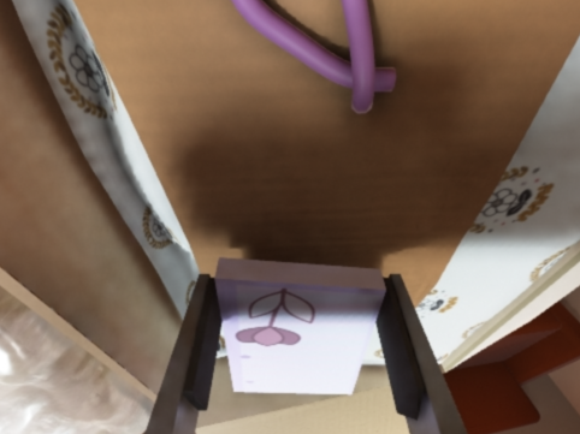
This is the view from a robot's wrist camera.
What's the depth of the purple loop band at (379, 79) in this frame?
7.8 cm
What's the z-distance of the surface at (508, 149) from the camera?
10.2 cm
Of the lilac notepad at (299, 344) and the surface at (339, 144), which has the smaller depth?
the surface at (339, 144)
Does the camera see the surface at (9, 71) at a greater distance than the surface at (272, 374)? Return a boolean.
false
